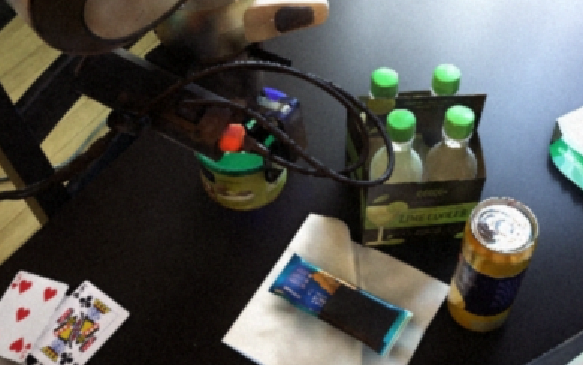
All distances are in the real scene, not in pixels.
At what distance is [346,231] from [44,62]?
1.502 meters

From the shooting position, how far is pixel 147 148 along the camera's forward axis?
878mm

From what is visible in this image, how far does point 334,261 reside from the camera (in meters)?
0.763

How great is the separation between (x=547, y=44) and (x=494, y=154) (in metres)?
0.193

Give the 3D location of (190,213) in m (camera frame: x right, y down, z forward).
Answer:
(-0.109, 0.033, 0.822)

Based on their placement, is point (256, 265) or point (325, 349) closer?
point (325, 349)

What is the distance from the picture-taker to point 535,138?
861mm

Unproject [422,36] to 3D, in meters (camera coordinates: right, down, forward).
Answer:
(0.165, -0.184, 0.965)

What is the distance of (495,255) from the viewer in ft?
2.029

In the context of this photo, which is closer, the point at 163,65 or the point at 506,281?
the point at 163,65

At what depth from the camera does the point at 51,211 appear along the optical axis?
83.9 cm

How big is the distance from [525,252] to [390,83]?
0.628 feet

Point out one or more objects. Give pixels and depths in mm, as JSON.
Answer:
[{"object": "king face card", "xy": [71, 344], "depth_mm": 736}, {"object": "blue snack packet", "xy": [380, 325], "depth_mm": 712}]

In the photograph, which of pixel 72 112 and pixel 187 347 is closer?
pixel 187 347

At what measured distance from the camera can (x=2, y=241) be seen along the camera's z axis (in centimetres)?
169.6

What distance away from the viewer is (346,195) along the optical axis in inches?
32.58

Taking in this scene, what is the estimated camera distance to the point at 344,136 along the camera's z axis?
875mm

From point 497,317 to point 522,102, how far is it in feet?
0.979
